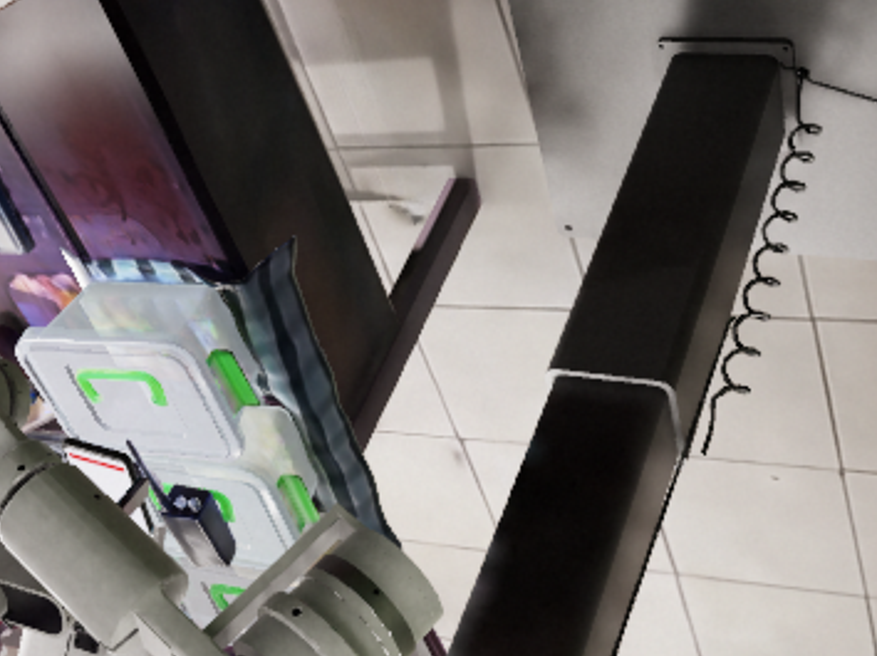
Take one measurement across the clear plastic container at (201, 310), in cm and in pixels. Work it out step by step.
True size ≈ 22.7 cm
Edge pixels: (78, 294), (257, 378)
Size in pixels = √((257 − 78)² + (378 − 294)²) = 198 px
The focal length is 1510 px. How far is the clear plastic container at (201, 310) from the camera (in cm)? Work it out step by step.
Depth = focal length × true size ÷ size in pixels = 1510 × 22.7 ÷ 198 = 173.1 cm
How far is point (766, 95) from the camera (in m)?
1.869
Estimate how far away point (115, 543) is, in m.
1.008
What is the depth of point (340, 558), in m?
1.005
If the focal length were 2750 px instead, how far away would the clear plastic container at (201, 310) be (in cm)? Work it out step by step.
Depth = focal length × true size ÷ size in pixels = 2750 × 22.7 ÷ 198 = 315.3 cm
